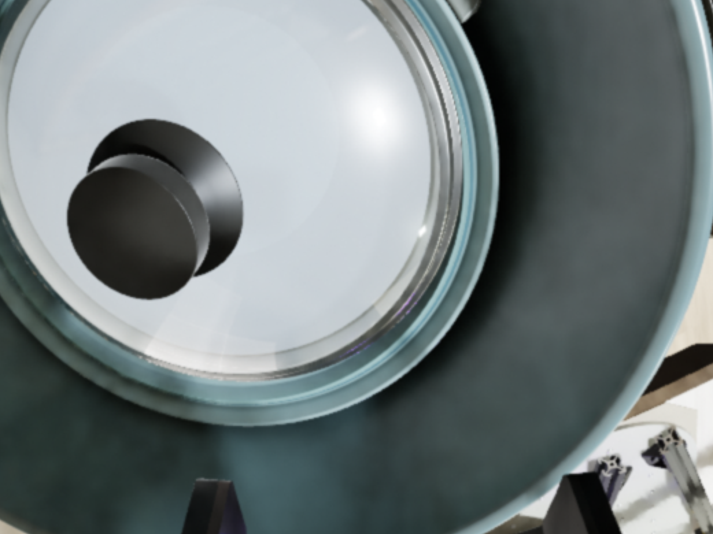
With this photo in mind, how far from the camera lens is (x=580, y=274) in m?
0.148

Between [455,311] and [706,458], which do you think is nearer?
[455,311]

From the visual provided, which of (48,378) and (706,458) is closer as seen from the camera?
(48,378)

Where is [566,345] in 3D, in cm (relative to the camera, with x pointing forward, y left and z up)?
(15.4, -6.6, -2.4)

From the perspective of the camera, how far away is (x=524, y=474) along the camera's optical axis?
156 mm

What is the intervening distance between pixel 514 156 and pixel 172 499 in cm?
20.2

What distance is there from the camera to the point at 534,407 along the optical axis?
0.532ft

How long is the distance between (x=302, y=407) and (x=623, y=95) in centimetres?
17.7

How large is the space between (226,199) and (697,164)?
0.413 feet

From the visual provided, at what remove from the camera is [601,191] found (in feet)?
0.437

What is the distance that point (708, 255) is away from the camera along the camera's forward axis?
123.6cm

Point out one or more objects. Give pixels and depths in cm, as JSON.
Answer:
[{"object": "clear lid", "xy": [143, 96], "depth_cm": 14.2}]

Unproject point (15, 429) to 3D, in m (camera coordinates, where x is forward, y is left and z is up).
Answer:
(0.197, 0.156, -0.074)

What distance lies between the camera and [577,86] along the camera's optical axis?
12.6 centimetres

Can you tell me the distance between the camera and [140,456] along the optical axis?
0.220 m

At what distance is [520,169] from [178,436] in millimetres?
190

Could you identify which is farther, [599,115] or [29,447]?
[29,447]

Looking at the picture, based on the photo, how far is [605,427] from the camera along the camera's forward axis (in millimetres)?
134
